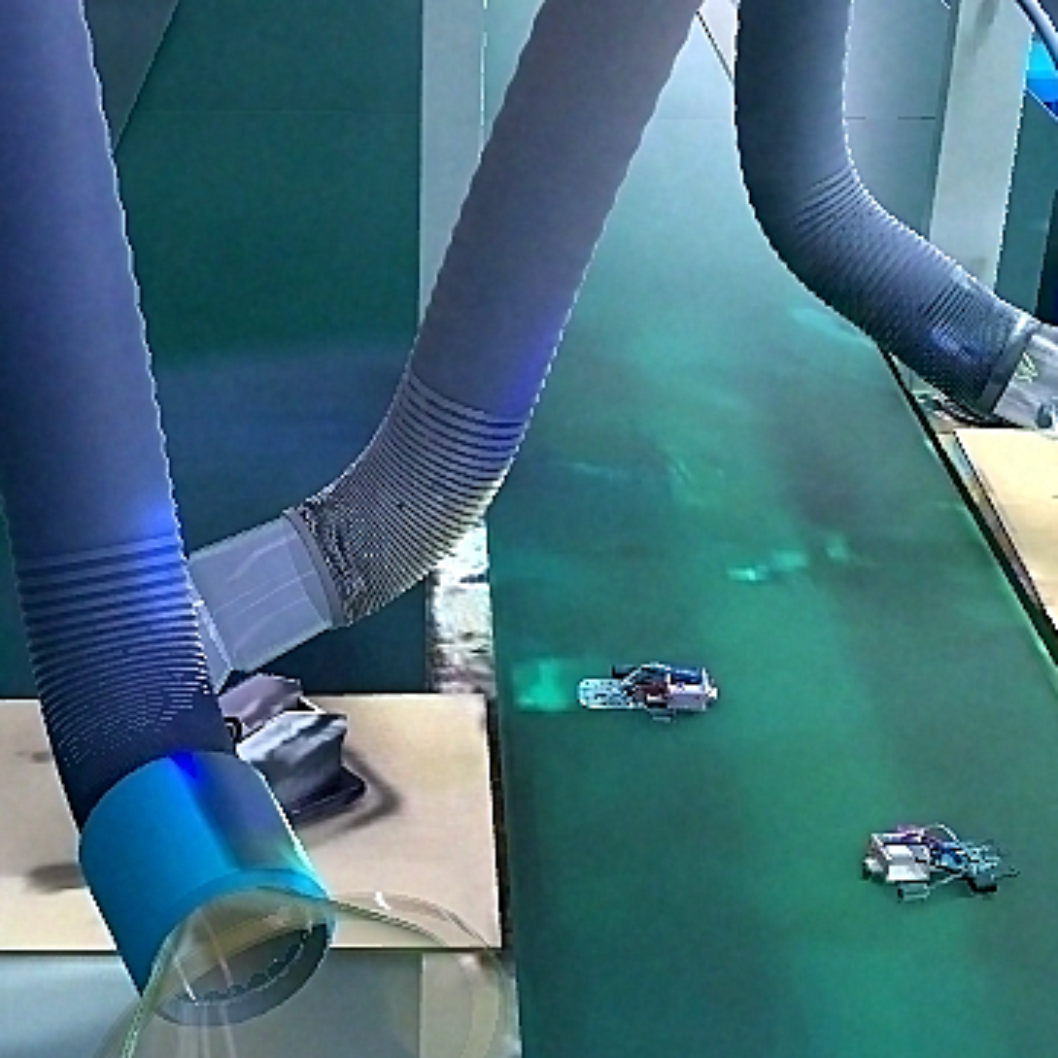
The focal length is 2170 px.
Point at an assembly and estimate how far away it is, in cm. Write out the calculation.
Position in the image: (607, 695)
Edges: (580, 693), (716, 693)
Span in pixels = 716 - 580 = 136 px
True span: about 8.8 cm
Depth = focal length * true span / span in pixels = 2170 * 8.8 / 136 = 140.4 cm
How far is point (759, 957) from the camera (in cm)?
118.1
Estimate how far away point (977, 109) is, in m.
1.764
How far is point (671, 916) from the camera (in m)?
1.214
